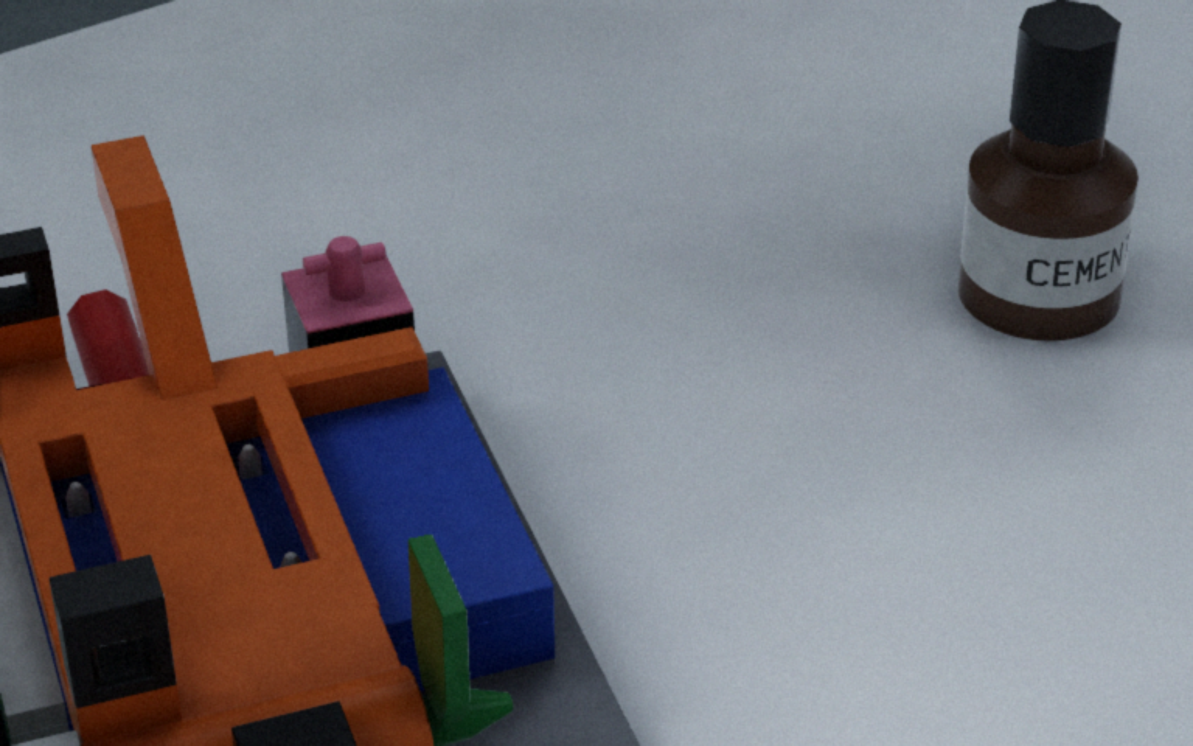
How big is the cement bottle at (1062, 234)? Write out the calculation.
Actual size: about 3.9 cm
Edge pixels: (963, 225), (1129, 240)
Size in pixels = sqrt((1129 - 963)^2 + (240 - 225)^2) = 167 px
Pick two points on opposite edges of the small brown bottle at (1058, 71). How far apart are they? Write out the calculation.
Actual size: about 2.3 cm
Edge pixels: (1014, 66), (1113, 79)
Size in pixels = sqrt((1113 - 1014)^2 + (79 - 66)^2) = 100 px
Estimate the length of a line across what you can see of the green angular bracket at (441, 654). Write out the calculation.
Actual size: about 3.3 cm
Edge pixels: (435, 542), (445, 724)
Size in pixels = sqrt((445 - 435)^2 + (724 - 542)^2) = 182 px
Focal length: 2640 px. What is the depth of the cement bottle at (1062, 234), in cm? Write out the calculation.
Distance = focal length * actual size / size in pixels = 2640 * 3.9 / 167 = 61.7 cm
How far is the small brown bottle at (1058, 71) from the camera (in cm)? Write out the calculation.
Distance = focal length * actual size / size in pixels = 2640 * 2.3 / 100 = 60.7 cm
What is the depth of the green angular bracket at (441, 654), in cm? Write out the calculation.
Distance = focal length * actual size / size in pixels = 2640 * 3.3 / 182 = 47.9 cm
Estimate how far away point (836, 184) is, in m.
0.694
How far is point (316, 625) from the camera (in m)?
0.496
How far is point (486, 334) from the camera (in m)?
0.642
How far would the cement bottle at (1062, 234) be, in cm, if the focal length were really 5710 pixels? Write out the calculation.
Distance = focal length * actual size / size in pixels = 5710 * 3.9 / 167 = 133.3 cm
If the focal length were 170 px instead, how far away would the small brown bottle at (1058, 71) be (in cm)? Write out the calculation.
Distance = focal length * actual size / size in pixels = 170 * 2.3 / 100 = 3.9 cm
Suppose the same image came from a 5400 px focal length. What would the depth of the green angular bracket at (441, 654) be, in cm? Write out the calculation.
Distance = focal length * actual size / size in pixels = 5400 * 3.3 / 182 = 97.9 cm
